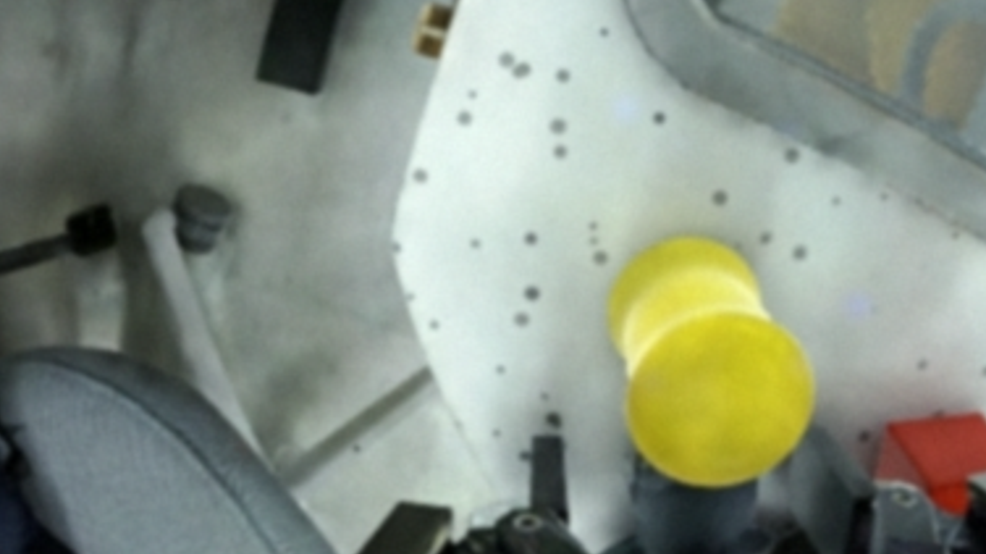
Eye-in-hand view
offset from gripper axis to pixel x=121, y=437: left: 243 millimetres; down: 56 millimetres
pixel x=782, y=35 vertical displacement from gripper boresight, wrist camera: up: 110 millimetres
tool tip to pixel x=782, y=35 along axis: 50 millimetres
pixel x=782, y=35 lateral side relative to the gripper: right
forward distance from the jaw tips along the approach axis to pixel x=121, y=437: 124 millimetres
